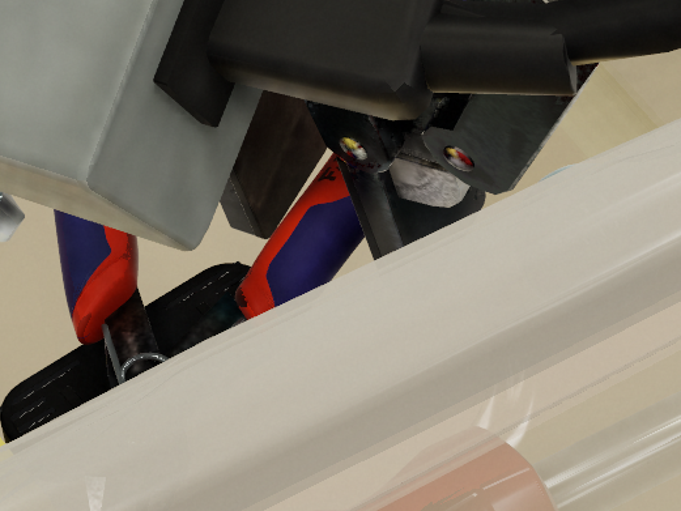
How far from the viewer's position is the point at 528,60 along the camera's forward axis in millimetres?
182

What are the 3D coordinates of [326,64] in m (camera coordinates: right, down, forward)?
(-0.001, -0.014, 0.185)

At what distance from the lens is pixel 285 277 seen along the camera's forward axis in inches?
14.85

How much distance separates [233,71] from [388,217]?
17.7cm

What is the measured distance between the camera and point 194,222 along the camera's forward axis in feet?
0.646

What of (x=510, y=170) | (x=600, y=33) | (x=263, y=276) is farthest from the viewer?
(x=263, y=276)

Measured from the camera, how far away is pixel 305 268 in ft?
1.244

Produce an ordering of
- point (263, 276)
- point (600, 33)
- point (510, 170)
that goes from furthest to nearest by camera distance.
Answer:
point (263, 276), point (510, 170), point (600, 33)

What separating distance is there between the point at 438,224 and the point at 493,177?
0.046 m

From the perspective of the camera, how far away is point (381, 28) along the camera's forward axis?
0.605 feet

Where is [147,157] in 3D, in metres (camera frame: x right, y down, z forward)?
(-0.015, -0.007, 0.188)

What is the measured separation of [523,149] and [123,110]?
14.7cm

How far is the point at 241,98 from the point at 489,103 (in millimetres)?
124

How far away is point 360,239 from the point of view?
390 millimetres

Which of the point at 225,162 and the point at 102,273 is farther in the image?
the point at 102,273

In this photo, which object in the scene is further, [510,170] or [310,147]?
[310,147]

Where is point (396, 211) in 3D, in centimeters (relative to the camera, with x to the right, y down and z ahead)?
(0.8, -0.7, 36.5)

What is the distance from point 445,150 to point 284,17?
0.488 feet

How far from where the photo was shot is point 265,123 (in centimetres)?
38.4

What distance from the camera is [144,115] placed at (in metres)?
0.186

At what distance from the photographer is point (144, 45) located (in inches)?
7.20

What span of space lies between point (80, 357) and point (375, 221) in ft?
0.170
